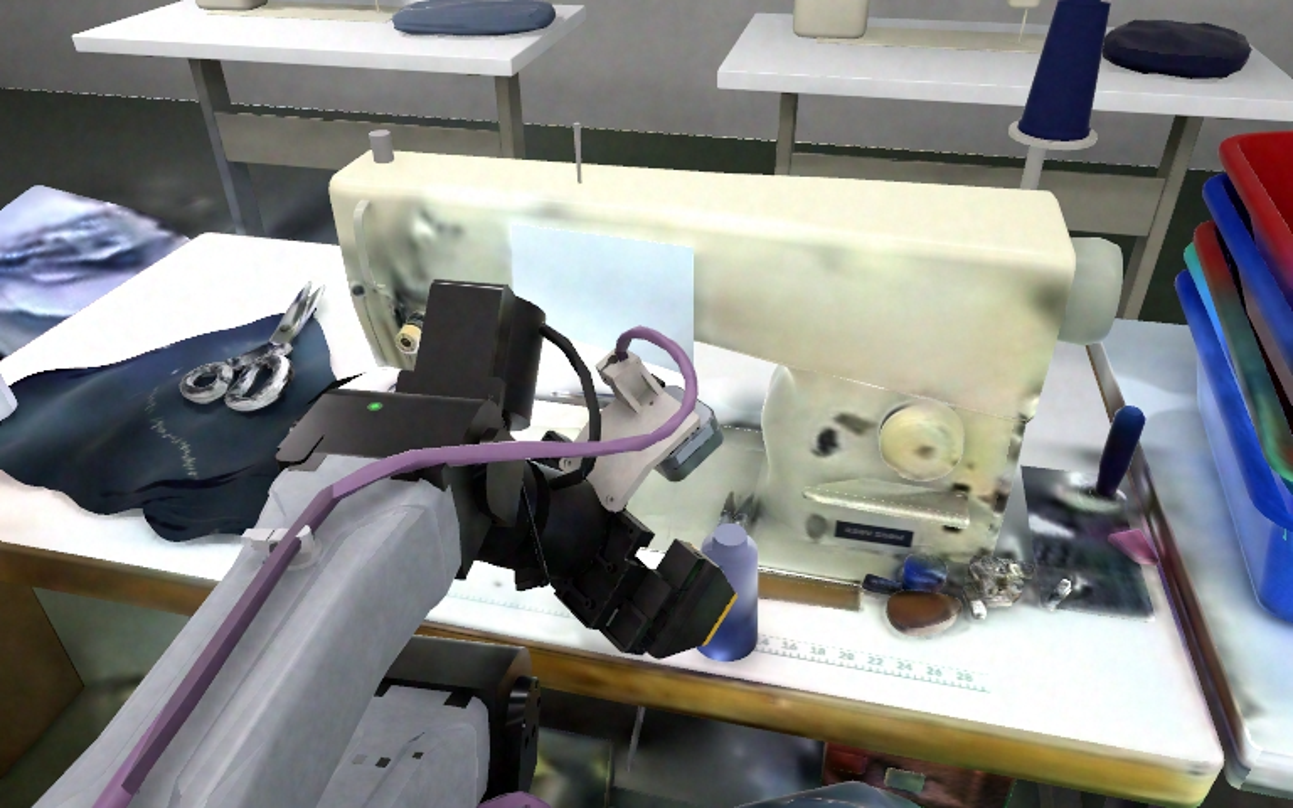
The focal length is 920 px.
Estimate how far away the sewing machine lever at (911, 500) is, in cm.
65.9
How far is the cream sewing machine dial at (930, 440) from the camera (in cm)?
62.4
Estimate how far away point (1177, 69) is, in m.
1.828
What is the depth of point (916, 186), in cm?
68.5
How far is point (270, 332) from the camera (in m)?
1.033
